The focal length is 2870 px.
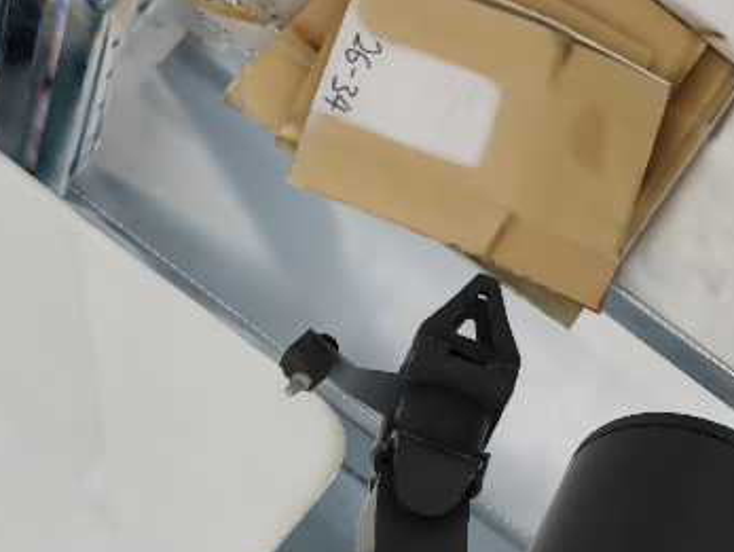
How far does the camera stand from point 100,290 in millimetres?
1998

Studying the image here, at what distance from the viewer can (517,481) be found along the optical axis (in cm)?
228.8

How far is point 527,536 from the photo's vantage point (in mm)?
2270

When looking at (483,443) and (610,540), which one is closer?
(610,540)

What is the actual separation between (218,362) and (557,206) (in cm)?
27.2

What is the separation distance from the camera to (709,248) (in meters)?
1.944

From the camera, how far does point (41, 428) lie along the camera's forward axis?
6.386 feet

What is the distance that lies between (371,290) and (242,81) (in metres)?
0.448

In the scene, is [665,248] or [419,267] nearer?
[665,248]

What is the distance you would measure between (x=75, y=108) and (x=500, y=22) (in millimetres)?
412

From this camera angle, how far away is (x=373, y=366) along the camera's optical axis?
2.309 metres

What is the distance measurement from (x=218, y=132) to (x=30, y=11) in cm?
28.5

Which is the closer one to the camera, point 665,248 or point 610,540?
point 610,540

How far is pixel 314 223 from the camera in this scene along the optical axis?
7.728ft

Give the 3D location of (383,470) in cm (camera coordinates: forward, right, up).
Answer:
(171.9, 1.0, -11.6)

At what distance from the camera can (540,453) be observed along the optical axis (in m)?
2.303

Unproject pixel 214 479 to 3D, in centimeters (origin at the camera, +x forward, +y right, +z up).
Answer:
(195.4, -10.3, -13.8)
